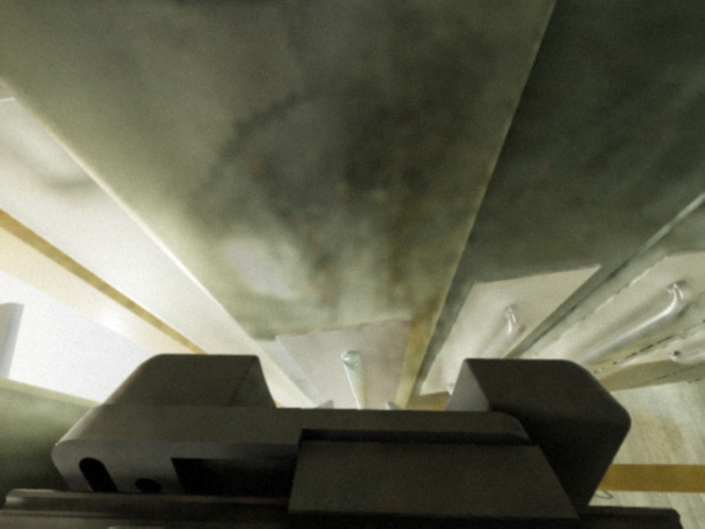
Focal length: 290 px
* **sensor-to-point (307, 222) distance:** 7.0 centimeters
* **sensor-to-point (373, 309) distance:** 11.1 centimeters
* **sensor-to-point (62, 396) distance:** 6.7 centimeters
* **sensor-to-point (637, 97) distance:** 6.7 centimeters
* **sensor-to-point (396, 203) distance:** 6.9 centimeters
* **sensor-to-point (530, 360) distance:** 4.8 centimeters
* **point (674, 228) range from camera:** 11.2 centimeters
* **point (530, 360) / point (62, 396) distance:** 9.8 centimeters
